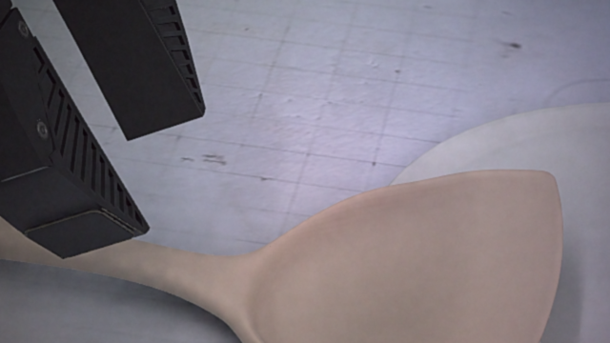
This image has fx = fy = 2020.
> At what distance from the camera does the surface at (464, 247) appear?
61.5 cm.
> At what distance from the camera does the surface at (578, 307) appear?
62.2 cm.
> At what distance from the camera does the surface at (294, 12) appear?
80.1 cm.
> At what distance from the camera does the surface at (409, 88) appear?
75.5 cm.
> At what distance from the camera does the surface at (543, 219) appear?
61.4 cm.
